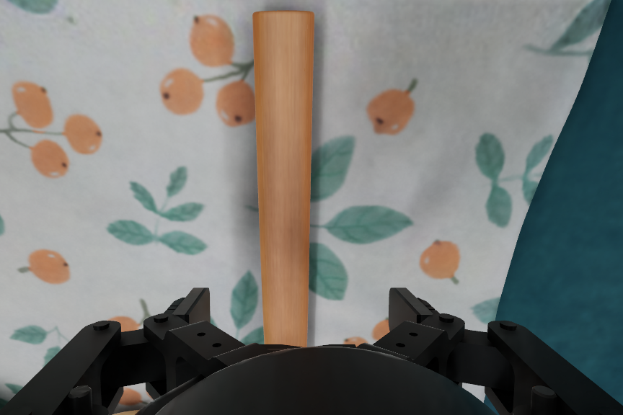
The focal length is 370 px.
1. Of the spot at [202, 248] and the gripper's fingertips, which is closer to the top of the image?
the spot at [202, 248]
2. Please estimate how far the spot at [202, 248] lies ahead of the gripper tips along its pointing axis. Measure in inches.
1.6 inches
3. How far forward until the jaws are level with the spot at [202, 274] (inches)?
1.9 inches
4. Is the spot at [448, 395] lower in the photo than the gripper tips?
yes
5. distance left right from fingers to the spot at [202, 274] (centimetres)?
left by 5.8 centimetres
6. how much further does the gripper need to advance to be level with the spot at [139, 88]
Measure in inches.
0.4 inches
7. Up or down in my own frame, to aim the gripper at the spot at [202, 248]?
up
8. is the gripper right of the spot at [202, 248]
yes
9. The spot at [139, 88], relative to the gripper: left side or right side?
left
